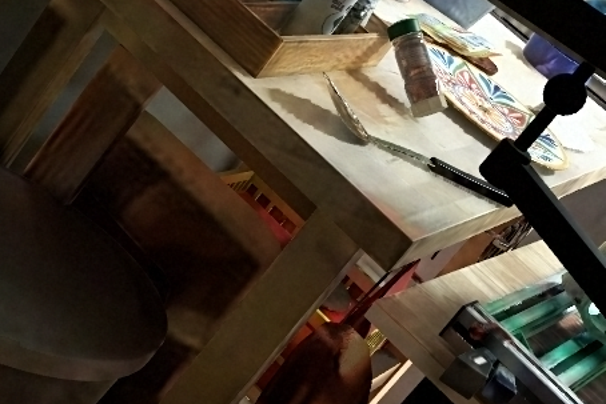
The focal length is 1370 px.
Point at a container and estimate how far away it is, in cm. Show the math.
Location: (425, 76)
Edges: (405, 34), (431, 114)
Size in the image = sqrt((431 - 405)**2 + (114 - 34)**2) = 84 px
Physical size ~ 10.1 cm
Distance from the camera = focal length * physical size / size in the image = 1370 * 10.1 / 84 = 164.7 cm
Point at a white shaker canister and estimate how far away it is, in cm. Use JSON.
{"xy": [319, 3], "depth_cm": 152.5}
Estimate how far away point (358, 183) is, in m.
1.348
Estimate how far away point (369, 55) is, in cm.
166.7
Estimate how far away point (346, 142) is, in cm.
142.7
